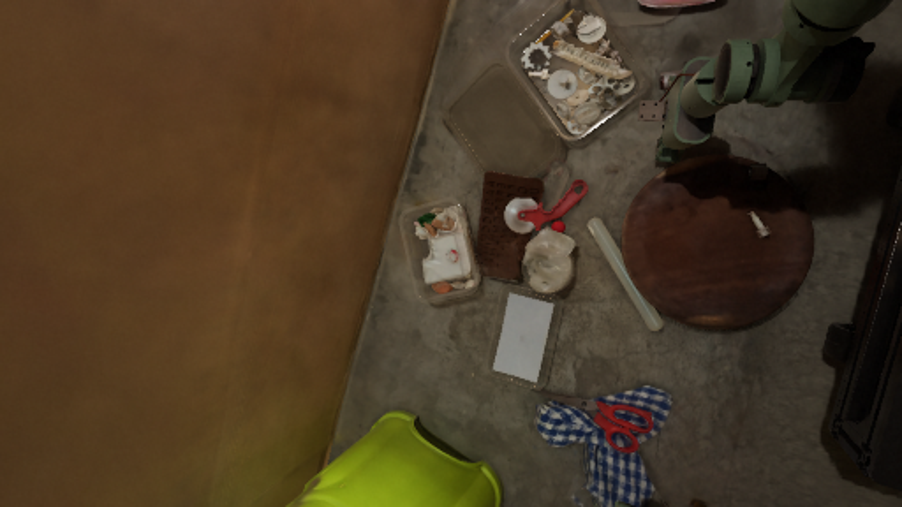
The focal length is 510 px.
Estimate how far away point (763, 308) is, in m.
0.82
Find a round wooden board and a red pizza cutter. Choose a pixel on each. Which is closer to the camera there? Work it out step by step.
Round wooden board: at (721, 273), depth: about 83.5 cm
Red pizza cutter: at (531, 217), depth: about 97.9 cm
Compare the depths: 83.5 < 97.9
Closer: round wooden board
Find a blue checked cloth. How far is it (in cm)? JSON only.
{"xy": [621, 477], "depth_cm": 91.4}
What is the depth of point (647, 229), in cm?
87.2
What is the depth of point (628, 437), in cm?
92.8
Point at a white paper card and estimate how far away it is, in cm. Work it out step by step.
Pixel: (524, 315)
Edge pixels: (514, 376), (531, 298)
Size in pixels = sqrt((531 - 514)^2 + (376 - 298)^2) = 80 px
Actual size: about 16.1 cm
Depth = focal length * actual size / size in pixels = 510 * 16.1 / 80 = 102.6 cm
